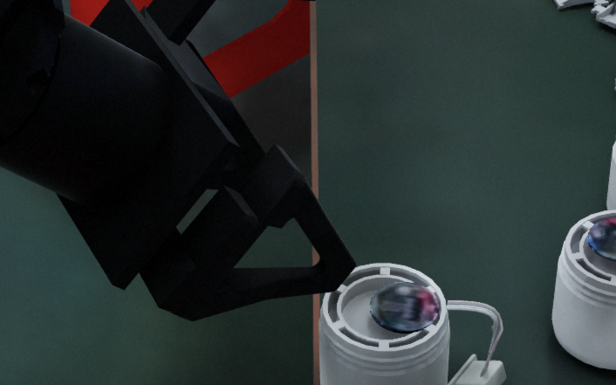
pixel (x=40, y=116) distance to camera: 69.2 cm
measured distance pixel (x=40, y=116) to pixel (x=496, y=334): 24.8 cm
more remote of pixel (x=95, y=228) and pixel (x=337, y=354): pixel (x=337, y=354)
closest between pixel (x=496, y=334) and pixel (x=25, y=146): pixel (x=25, y=146)
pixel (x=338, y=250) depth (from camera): 77.3 cm
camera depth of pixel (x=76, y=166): 71.2 cm
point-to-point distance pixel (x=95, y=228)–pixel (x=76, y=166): 3.2 cm
